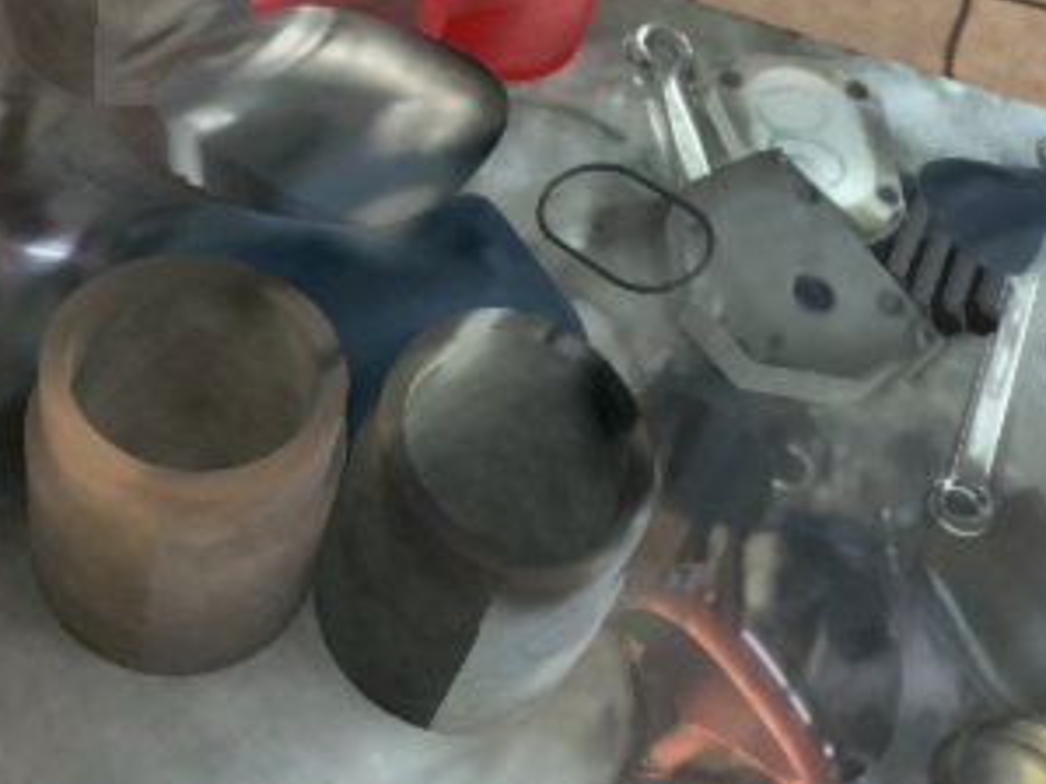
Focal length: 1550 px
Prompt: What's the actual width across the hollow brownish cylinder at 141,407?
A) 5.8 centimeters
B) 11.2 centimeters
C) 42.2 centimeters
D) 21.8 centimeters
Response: B) 11.2 centimeters

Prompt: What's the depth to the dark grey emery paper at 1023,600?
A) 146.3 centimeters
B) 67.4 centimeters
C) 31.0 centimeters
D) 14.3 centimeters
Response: B) 67.4 centimeters

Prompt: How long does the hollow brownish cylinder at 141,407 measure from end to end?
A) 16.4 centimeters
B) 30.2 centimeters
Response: A) 16.4 centimeters

